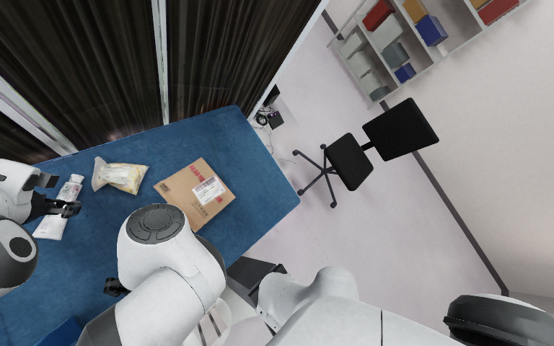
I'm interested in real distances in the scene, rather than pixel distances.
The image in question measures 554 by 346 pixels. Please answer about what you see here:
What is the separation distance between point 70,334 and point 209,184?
0.484 meters

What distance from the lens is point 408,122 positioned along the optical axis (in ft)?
4.674

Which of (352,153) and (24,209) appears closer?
(24,209)

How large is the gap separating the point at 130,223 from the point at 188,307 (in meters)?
0.133

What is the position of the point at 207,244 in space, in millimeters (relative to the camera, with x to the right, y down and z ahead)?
(-117, 120, 309)

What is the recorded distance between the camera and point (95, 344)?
0.182m

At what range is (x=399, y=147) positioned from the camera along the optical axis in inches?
61.12

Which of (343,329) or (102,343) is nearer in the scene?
(343,329)

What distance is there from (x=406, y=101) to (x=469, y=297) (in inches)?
60.46

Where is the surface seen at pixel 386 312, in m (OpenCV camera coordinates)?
(0.104, 0.133, 0.176)

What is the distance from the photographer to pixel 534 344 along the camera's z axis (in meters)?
0.153

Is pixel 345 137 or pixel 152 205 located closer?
pixel 152 205

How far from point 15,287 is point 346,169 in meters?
1.635

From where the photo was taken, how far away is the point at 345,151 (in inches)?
64.31

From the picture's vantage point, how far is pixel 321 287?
454 mm

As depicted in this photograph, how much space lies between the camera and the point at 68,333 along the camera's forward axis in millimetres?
439

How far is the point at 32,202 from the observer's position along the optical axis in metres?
0.351

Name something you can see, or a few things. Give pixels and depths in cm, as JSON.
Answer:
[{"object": "brown cardboard box", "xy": [200, 185], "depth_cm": 66.2}, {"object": "snack bag", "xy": [130, 179], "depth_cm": 61.6}]
